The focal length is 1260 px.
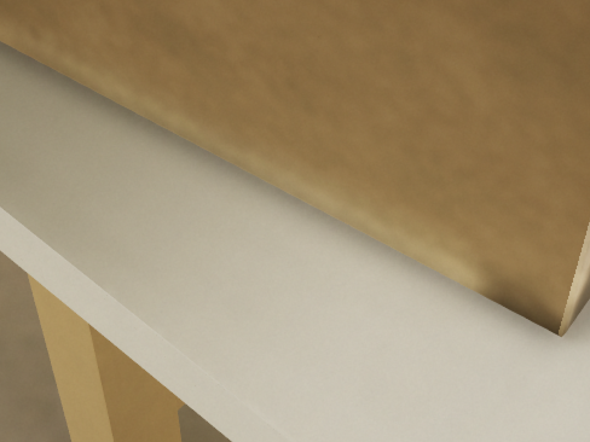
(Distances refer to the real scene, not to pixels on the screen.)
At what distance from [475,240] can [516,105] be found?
0.035 m

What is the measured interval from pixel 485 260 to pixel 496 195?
17 millimetres

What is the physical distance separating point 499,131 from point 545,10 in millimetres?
27

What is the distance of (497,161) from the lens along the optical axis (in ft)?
0.674

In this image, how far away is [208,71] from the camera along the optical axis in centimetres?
23.7

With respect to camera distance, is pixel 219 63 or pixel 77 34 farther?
pixel 77 34

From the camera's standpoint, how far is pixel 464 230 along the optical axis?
0.727 ft

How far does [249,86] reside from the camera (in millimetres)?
233

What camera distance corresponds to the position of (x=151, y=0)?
234 millimetres

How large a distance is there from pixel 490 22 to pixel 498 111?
17 mm

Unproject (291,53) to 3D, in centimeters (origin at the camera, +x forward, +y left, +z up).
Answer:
(21.9, 0.1, 2.9)

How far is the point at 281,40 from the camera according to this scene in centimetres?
21.9

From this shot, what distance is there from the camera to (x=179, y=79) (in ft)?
0.802

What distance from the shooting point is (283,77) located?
0.738 ft

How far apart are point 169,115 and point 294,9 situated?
52mm

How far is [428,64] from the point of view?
20.1 centimetres

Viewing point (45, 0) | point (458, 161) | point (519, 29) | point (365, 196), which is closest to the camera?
point (519, 29)

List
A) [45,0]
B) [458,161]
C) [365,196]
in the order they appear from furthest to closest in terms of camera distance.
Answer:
[45,0] > [365,196] > [458,161]

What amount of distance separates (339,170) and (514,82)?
0.049m

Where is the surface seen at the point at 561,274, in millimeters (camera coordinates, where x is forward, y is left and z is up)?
(214, -45, -9)

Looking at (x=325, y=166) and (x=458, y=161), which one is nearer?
(x=458, y=161)

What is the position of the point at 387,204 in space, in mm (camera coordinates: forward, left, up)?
(230, -17, 3)

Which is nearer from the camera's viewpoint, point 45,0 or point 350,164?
point 350,164
